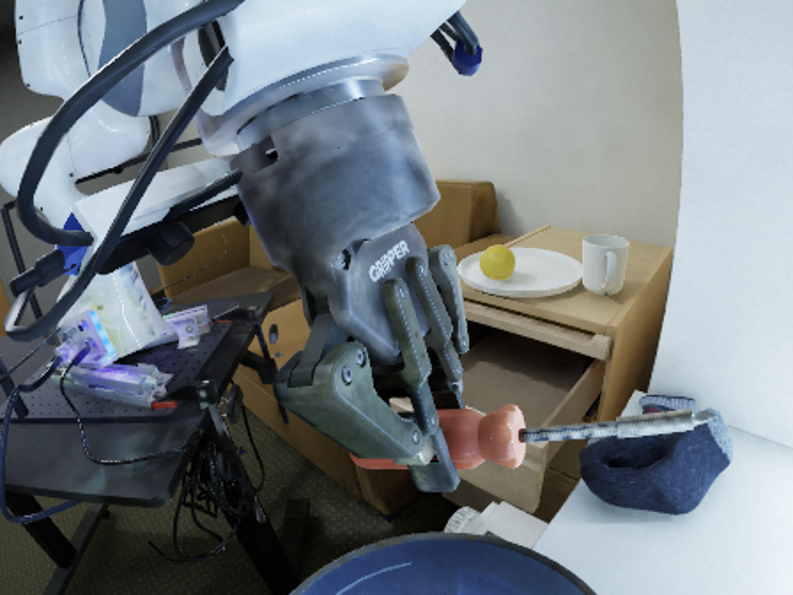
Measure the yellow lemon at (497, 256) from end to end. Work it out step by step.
Actual size: about 6.7 cm
Edges: (497, 244), (497, 279)
Size in pixels = 279 - 244 = 35 px
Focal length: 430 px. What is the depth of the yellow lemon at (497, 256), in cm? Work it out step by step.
Distance = focal length * actual size / size in pixels = 430 * 6.7 / 35 = 82.3 cm
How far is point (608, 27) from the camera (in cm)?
83.2
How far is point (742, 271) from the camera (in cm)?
28.7
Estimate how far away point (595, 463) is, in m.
0.285
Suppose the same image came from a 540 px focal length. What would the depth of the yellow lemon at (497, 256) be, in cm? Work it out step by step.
Distance = focal length * actual size / size in pixels = 540 * 6.7 / 35 = 103.4 cm
